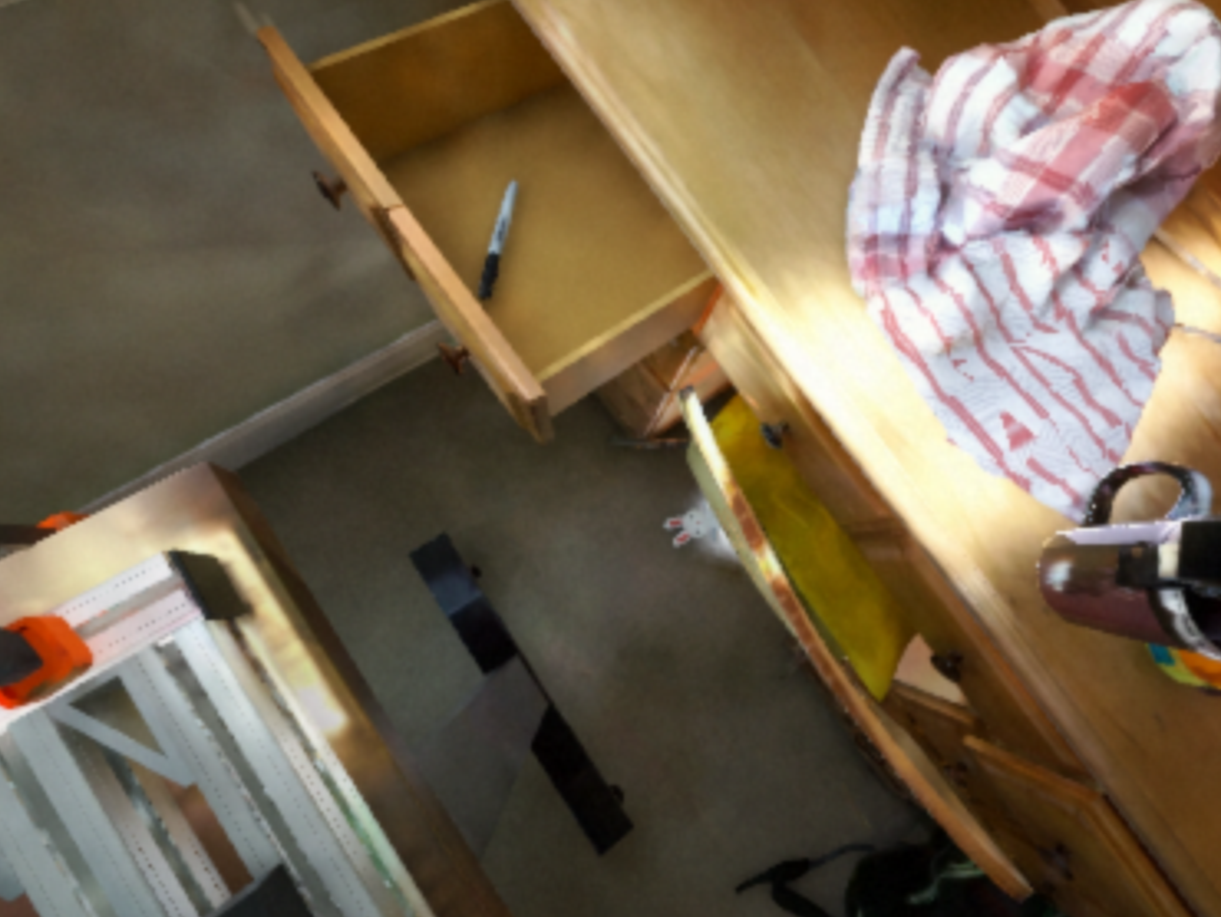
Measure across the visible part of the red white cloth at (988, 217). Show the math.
Actual span ≈ 22.1 cm
Edge pixels: (854, 179), (1141, 262)
Apparent span = √((1141 − 854)² + (262 − 179)²) = 299 px
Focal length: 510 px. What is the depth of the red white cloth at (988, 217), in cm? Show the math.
Distance = focal length × actual span / apparent span = 510 × 22.1 / 299 = 37.7 cm
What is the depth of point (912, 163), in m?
0.40
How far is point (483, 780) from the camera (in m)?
0.53
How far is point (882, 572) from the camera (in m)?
0.50
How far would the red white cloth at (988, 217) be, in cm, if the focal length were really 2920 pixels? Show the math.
Distance = focal length × actual span / apparent span = 2920 × 22.1 / 299 = 215.8 cm
